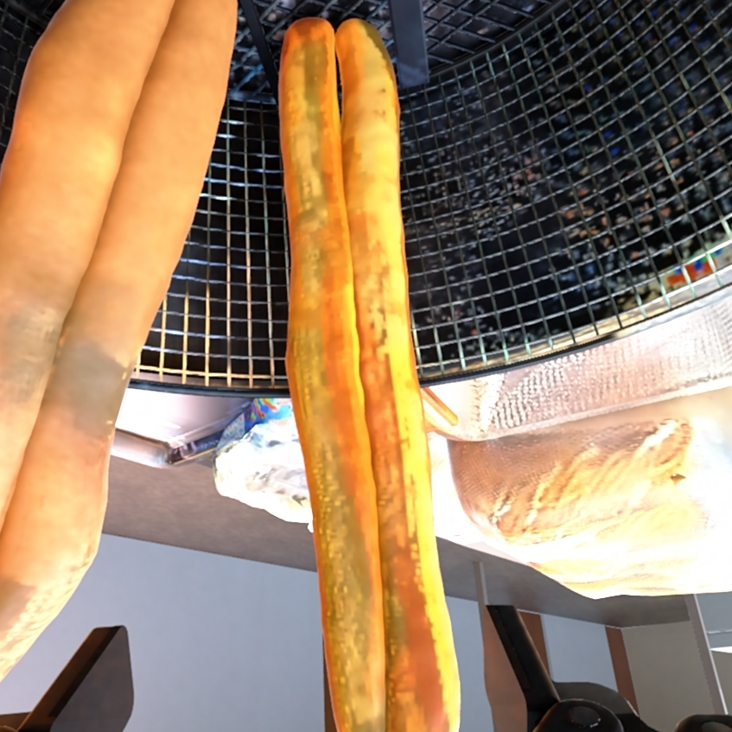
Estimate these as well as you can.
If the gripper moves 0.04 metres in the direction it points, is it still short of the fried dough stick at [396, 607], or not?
yes
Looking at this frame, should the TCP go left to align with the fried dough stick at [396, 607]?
no
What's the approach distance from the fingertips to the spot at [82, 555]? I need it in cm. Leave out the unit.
9.8
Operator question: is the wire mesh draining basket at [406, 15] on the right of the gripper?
yes
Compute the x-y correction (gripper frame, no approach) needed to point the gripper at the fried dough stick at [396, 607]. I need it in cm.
right 2.8, then down 4.6
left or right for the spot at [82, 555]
left
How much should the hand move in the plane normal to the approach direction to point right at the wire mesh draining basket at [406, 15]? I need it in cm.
right 3.8, then up 22.5
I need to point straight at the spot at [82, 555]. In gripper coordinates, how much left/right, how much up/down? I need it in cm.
left 9.7, then down 2.1
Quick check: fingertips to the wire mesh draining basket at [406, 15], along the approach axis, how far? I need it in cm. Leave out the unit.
21.1
